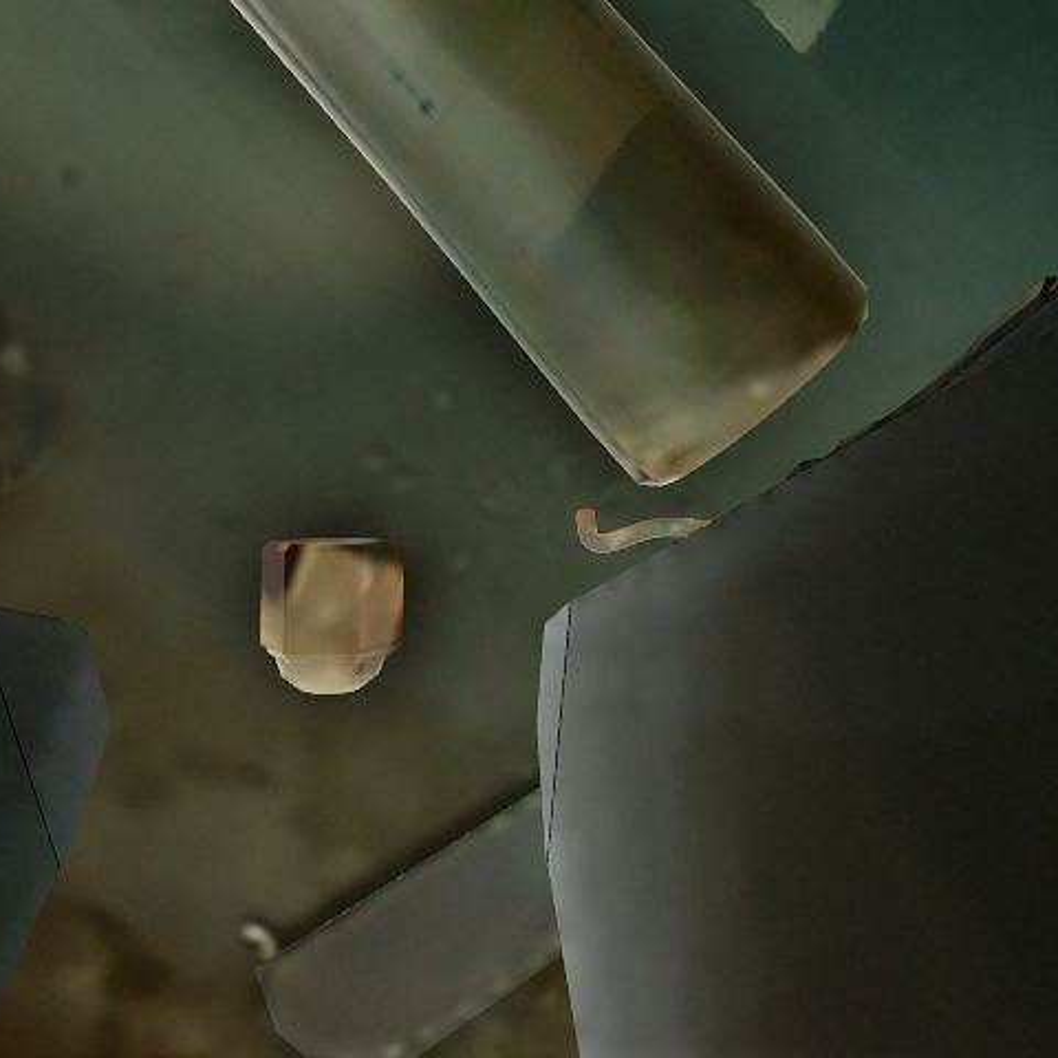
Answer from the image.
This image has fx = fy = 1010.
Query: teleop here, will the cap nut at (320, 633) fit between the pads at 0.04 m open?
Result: yes
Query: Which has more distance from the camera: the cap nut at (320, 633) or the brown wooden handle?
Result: cap nut
